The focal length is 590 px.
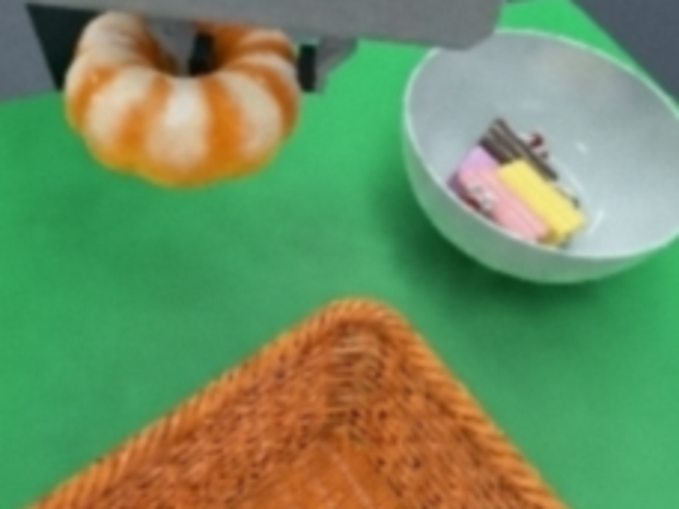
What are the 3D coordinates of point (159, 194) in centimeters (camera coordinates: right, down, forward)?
(-13.3, -5.0, 44.0)

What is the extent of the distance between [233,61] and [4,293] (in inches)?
9.24

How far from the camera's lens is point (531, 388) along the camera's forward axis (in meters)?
0.398

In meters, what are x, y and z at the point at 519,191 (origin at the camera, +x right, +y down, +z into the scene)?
(0.127, -0.049, 0.417)

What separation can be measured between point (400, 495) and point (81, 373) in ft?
0.649

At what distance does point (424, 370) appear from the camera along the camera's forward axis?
1.003 feet

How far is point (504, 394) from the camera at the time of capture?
39.5 centimetres

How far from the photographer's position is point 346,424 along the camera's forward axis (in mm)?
362

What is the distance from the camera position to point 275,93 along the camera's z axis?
264 mm

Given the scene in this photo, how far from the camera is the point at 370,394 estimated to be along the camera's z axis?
0.344m

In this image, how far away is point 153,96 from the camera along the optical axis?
24.1cm

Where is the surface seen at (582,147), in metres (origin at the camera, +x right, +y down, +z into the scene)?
(0.196, -0.092, 0.471)

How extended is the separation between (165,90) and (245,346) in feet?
0.640

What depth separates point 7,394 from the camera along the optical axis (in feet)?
1.199

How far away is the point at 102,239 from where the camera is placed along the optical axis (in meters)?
0.420

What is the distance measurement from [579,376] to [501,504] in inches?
5.49

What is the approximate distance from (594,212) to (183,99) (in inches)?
13.23
